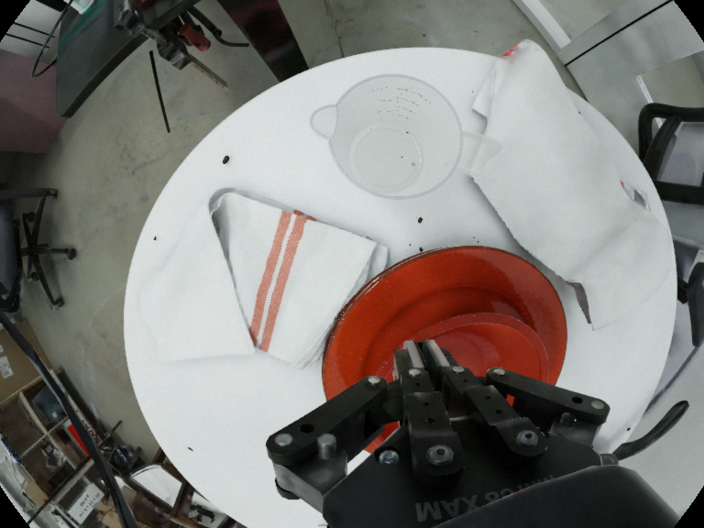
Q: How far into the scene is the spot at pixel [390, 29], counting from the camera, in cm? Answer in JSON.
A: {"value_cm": 83.9}
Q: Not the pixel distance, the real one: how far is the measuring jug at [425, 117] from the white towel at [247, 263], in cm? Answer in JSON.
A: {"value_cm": 19.7}
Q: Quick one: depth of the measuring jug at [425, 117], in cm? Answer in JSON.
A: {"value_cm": 19.3}
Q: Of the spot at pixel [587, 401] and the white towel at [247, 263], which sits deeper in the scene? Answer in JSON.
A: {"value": "white towel at [247, 263]"}
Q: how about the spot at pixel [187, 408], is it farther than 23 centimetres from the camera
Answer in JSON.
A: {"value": true}
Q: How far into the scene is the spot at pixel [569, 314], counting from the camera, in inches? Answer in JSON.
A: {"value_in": 10.4}
